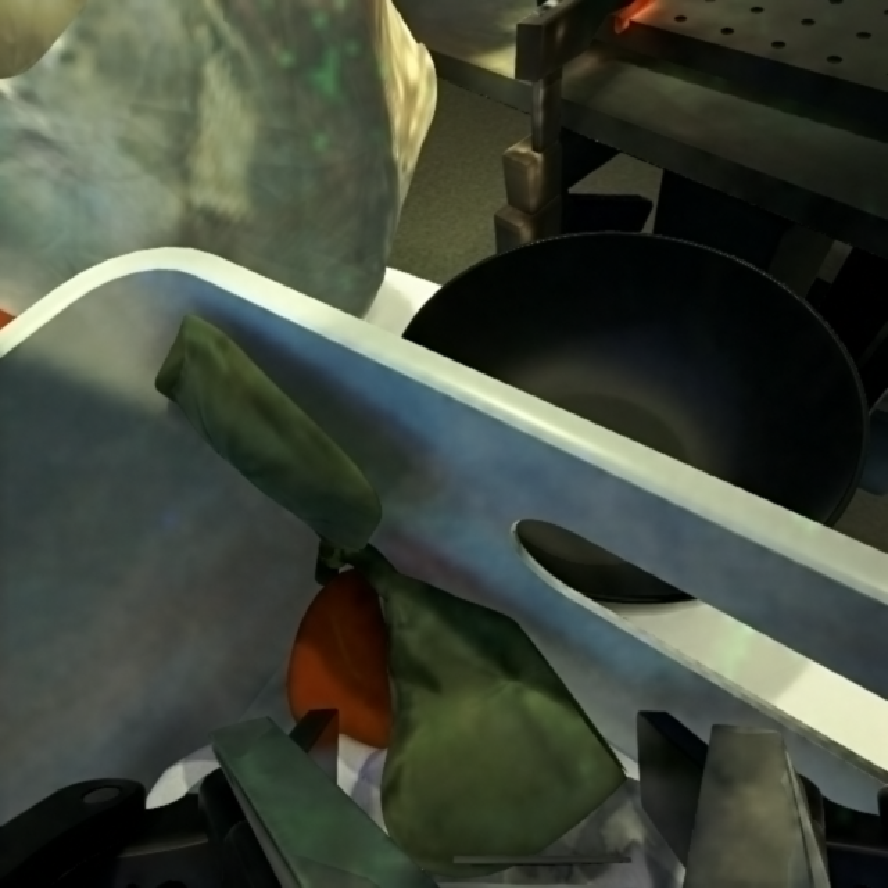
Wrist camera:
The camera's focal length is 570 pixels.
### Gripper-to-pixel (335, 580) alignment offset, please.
4.6 cm to the left / 3.4 cm up

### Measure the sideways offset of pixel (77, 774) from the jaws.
11.6 cm to the left

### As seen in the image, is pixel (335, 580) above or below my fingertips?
above

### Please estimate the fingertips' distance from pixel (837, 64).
around 30.6 cm

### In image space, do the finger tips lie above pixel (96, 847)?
yes

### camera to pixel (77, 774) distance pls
around 16.4 cm

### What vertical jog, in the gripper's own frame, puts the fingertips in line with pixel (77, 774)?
1.9 cm down

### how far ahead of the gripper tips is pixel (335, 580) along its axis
around 4.8 cm

